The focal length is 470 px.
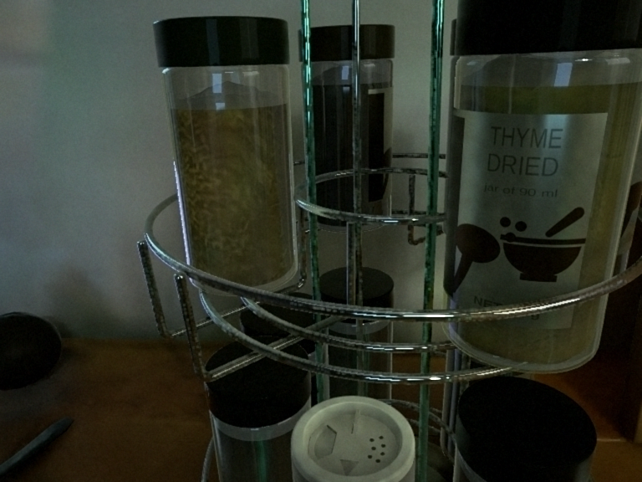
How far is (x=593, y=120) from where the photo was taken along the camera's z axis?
9.7 cm

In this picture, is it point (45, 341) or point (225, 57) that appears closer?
point (225, 57)

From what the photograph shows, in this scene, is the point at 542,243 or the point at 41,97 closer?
the point at 542,243

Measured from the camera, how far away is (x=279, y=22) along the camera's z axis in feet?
0.48

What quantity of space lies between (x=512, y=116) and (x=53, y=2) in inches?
13.28

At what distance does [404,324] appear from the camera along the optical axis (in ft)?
1.26

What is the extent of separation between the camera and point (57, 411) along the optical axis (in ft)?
1.09

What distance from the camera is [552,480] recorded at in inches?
5.59

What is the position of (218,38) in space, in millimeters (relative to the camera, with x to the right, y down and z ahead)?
(-30, -59, 137)

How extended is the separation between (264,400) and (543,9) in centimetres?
14.8

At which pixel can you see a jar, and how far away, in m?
(251, 245), 0.161 m

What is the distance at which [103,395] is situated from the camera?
34.8 cm

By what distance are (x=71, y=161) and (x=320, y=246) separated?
0.20 meters

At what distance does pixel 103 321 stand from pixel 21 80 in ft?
0.67

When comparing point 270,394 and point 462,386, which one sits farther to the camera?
point 462,386

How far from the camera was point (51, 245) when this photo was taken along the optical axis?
15.34 inches

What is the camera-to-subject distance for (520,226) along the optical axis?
4.24 inches

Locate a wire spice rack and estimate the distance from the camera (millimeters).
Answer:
(438, 466), 265 millimeters

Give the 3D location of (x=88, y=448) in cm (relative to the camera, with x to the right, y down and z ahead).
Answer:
(-14.9, 13.3, 29.9)
